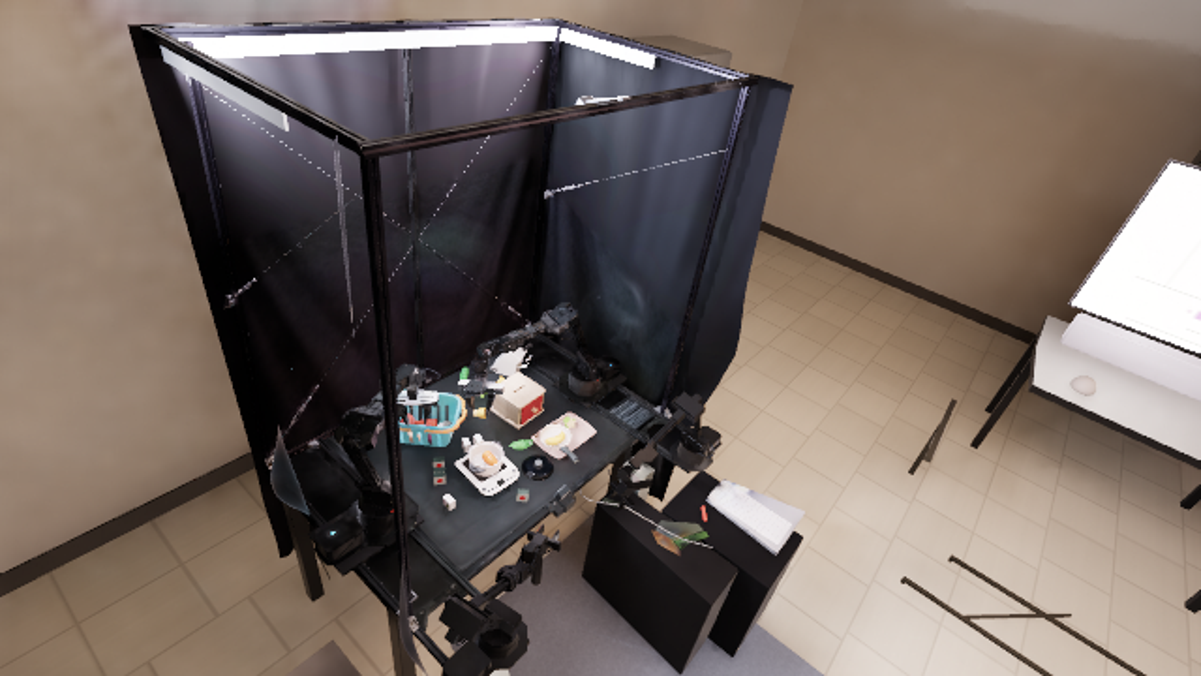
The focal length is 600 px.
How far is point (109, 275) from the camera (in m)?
2.016
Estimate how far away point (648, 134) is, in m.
1.981
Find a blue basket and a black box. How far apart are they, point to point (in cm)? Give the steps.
Blue basket: pixel (453, 402), depth ~ 214.6 cm
Black box: pixel (684, 618), depth ~ 217.5 cm
Offset in the image plane ~ 115.0 cm
Depth offset = 217.5 - 214.6 = 2.9 cm
Straight-line distance = sqrt(offset in the image plane**2 + depth offset**2) = sqrt(115.0**2 + 2.9**2) = 115.0 cm
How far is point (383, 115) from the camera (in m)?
1.695
